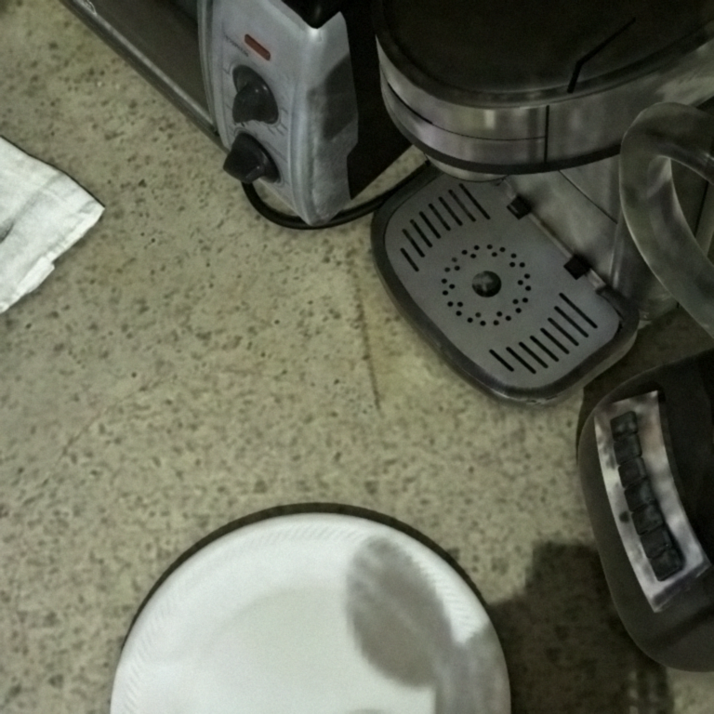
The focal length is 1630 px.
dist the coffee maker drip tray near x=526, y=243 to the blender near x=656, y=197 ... 0.271m
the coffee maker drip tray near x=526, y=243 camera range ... 1.006m
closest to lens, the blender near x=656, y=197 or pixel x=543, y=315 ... the blender near x=656, y=197
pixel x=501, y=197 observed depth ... 1.020m
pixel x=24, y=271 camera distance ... 1.037m
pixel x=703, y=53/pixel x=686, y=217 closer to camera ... pixel x=703, y=53
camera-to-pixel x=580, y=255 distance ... 0.995m
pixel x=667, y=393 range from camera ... 0.883m
